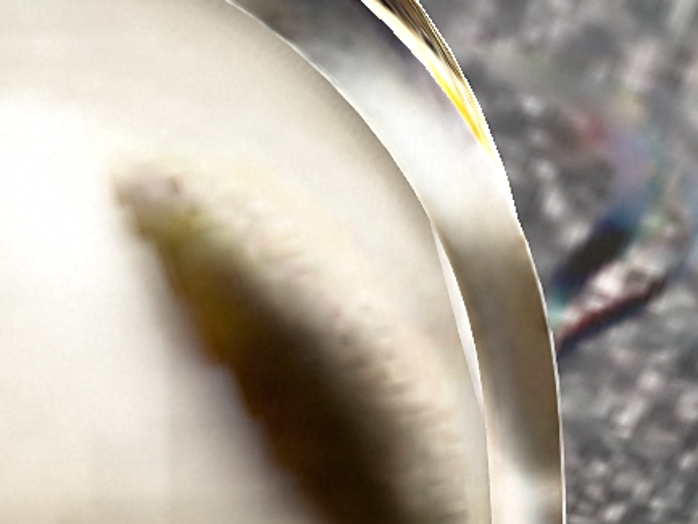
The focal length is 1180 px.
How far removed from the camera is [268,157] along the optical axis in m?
0.080

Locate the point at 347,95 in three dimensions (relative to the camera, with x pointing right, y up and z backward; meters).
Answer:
(0.000, 0.009, -0.068)

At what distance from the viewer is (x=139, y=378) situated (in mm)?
86

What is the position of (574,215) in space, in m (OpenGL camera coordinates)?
(0.050, 0.010, -0.256)

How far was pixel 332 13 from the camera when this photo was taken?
0.066 metres

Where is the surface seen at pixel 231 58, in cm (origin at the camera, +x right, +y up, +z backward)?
(-0.7, 1.3, -7.9)

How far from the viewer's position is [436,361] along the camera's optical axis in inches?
3.41

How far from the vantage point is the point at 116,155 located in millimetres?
81

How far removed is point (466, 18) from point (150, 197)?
16.5cm

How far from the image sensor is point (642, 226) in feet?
0.840

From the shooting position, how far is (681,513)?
29.8 centimetres

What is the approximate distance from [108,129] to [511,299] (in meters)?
0.029

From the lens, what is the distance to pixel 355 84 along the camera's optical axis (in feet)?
0.220

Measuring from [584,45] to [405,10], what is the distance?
0.575ft

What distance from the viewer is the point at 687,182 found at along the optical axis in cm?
25.0
